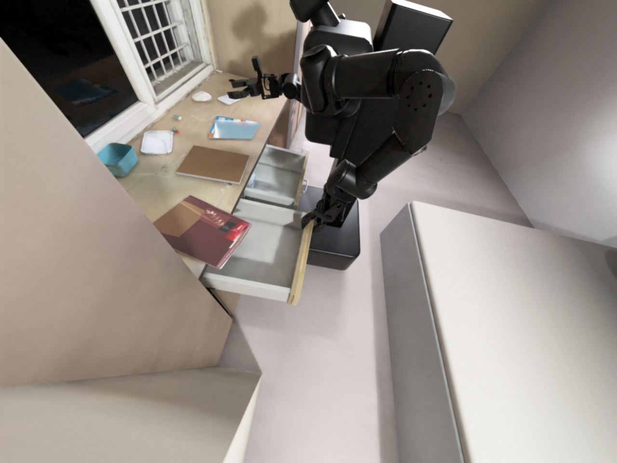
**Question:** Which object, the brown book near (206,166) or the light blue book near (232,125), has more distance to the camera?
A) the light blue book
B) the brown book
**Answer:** A

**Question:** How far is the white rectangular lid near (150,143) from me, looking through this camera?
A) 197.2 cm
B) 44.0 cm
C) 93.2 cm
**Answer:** C

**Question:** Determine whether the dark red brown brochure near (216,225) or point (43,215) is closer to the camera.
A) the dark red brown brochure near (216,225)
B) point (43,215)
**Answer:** B

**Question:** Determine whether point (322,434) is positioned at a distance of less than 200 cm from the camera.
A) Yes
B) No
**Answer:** A

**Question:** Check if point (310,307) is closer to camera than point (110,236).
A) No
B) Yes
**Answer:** A

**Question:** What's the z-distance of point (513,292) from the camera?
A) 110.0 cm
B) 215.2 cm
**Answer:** A

